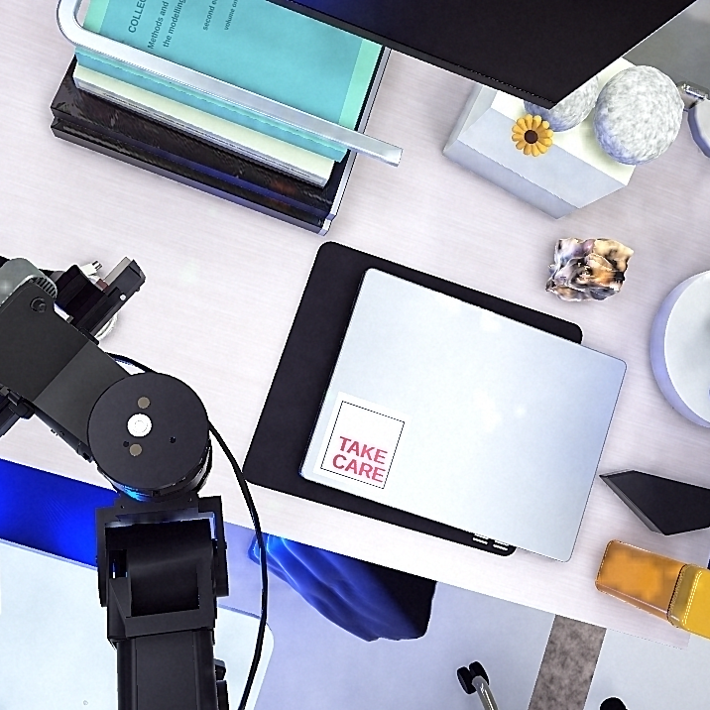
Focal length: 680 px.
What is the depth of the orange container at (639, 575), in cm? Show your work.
Physical span ≈ 5.7 cm
Endpoints: (630, 604), (648, 551)
Span in the image = √((648 − 630)² + (604 − 551)²) = 56 px
Depth = focal length × physical span ÷ span in the image = 680 × 5.7 ÷ 56 = 69.2 cm
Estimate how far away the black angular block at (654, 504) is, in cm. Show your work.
Physical span ≈ 5.9 cm
Endpoints: (648, 528), (661, 477)
Span in the image = √((661 − 648)² + (528 − 477)²) = 53 px
Depth = focal length × physical span ÷ span in the image = 680 × 5.9 ÷ 53 = 75.7 cm
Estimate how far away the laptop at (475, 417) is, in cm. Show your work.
Physical span ≈ 30.9 cm
Endpoints: (331, 370), (599, 458)
Span in the image = √((599 − 331)² + (458 − 370)²) = 282 px
Depth = focal length × physical span ÷ span in the image = 680 × 30.9 ÷ 282 = 74.5 cm
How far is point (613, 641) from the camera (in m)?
1.551
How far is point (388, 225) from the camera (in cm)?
72.8
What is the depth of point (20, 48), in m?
0.681
